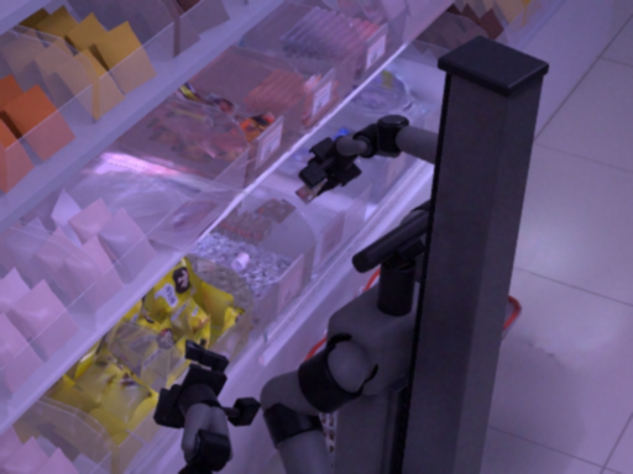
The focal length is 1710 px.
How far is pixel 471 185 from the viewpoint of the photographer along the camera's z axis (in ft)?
8.39

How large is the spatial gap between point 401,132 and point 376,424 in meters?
0.68

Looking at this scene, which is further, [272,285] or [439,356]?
[272,285]

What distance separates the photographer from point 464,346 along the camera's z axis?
2.71 metres

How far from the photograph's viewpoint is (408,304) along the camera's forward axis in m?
2.82

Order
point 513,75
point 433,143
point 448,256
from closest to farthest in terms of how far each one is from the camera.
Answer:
point 513,75, point 448,256, point 433,143

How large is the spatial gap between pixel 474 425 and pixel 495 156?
1.787 ft

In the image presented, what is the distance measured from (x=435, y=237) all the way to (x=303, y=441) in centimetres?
40.8

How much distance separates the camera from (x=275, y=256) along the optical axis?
3.40 m

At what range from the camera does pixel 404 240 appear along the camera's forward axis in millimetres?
2771

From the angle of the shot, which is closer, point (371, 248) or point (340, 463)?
point (371, 248)

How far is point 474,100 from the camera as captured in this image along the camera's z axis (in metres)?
2.49

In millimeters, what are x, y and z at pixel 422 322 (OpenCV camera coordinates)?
(169, 138, 2745)

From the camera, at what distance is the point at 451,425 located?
279.8cm

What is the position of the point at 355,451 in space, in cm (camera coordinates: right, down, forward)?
(6.7, 36.7, 292.7)

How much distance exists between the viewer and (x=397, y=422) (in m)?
2.88

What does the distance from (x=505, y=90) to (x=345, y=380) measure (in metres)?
0.57
